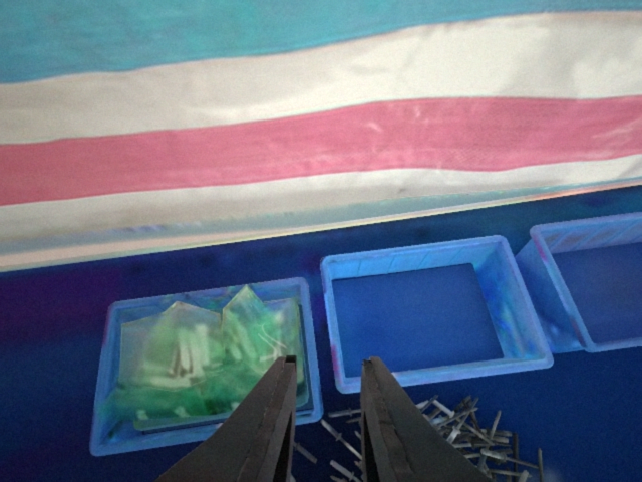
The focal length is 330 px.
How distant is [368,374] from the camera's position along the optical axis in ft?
0.263

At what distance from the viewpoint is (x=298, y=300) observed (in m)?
0.279

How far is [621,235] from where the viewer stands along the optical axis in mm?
285

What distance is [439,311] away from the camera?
0.926 feet

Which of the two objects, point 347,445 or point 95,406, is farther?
point 347,445

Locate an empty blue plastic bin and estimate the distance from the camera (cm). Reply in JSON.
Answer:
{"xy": [417, 314], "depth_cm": 28.2}

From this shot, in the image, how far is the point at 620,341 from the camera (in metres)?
0.222

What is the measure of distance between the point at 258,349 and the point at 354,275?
0.351ft

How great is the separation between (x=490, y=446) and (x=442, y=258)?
0.459 feet

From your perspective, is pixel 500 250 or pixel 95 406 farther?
pixel 500 250

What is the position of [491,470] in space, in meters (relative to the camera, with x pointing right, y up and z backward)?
(0.121, -0.164, -0.236)

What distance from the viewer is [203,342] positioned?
22.6 centimetres

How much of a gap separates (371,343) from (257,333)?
97 mm

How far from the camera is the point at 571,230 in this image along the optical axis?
0.872 feet

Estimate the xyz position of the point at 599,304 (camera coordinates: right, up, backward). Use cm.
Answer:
(23.7, -5.4, -28.2)

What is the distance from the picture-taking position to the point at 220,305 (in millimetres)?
266

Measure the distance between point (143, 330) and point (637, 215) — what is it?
38.6 cm

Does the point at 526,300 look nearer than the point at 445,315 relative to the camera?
Yes
